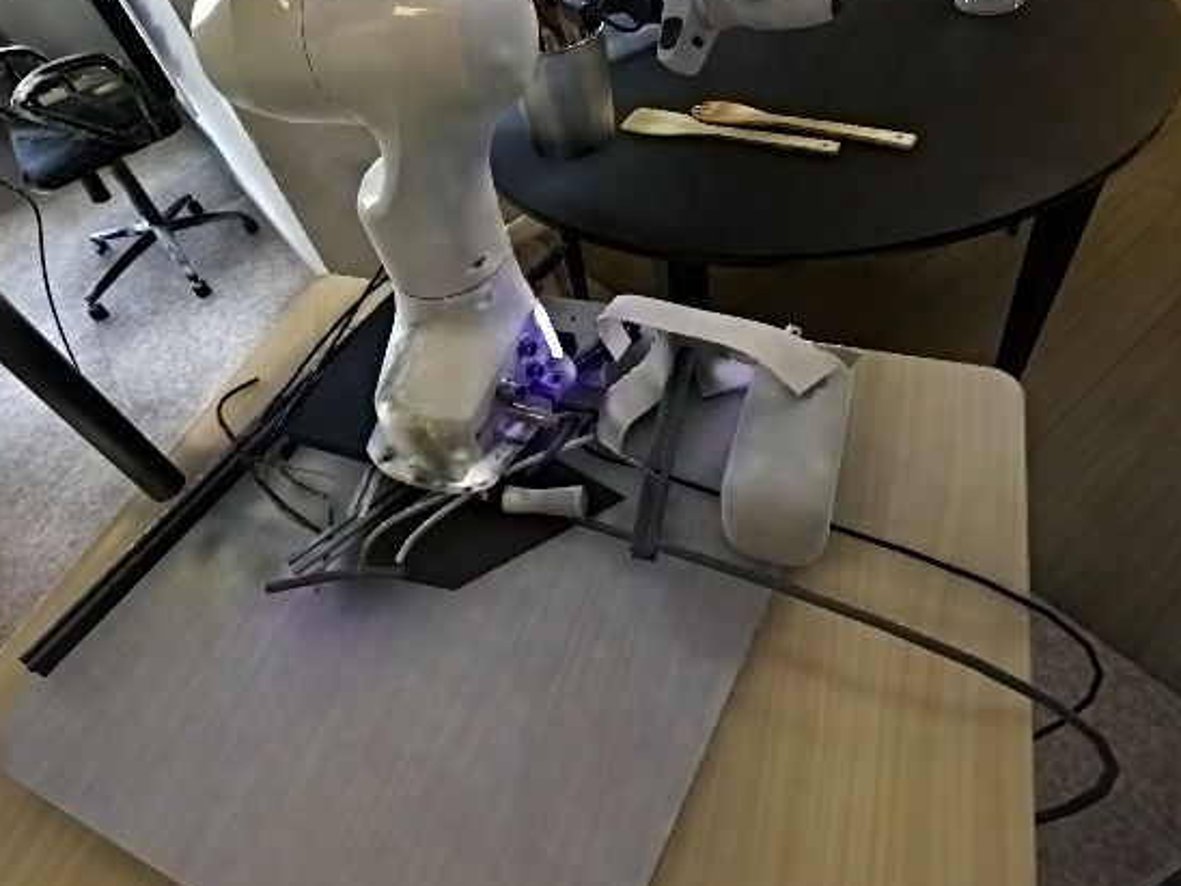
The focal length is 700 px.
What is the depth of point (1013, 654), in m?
0.49
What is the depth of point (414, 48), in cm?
40.8
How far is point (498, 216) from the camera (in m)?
0.58
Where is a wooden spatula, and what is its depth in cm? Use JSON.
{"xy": [662, 119], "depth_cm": 100.1}
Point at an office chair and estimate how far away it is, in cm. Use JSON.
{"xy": [130, 108], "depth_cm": 199.0}
